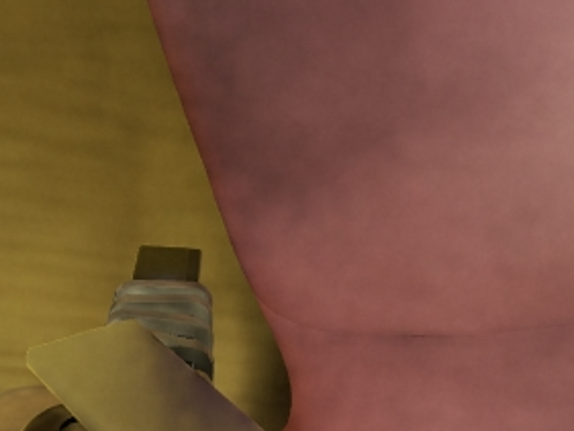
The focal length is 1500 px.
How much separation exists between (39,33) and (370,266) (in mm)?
49

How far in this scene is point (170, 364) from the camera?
0.11 meters

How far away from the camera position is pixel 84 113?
173mm

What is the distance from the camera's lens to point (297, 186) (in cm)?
14.0

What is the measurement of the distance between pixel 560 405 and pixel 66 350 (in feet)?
0.24

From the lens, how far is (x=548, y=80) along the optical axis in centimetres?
14.1

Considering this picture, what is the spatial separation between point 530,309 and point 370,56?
0.04 metres

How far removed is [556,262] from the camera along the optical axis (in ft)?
0.51

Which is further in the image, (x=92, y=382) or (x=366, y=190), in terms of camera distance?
(x=366, y=190)

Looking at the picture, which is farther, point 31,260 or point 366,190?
point 31,260

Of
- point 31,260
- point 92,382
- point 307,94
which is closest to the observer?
point 92,382

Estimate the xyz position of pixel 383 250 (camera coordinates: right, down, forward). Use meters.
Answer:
(0.009, 0.003, 0.147)

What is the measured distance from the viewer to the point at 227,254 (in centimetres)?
18.0

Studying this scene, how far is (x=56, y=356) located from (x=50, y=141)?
0.215 feet

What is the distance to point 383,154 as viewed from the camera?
0.14m

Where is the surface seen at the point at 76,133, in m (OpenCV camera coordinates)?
(-0.025, -0.010, 0.174)

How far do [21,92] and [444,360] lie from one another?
0.06m

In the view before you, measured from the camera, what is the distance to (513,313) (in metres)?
0.16

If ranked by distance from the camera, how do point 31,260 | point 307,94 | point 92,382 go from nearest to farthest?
point 92,382
point 307,94
point 31,260

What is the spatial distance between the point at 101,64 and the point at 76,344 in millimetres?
64

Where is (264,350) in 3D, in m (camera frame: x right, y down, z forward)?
(-0.003, 0.017, 0.185)

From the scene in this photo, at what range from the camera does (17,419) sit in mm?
128

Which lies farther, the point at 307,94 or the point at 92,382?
the point at 307,94
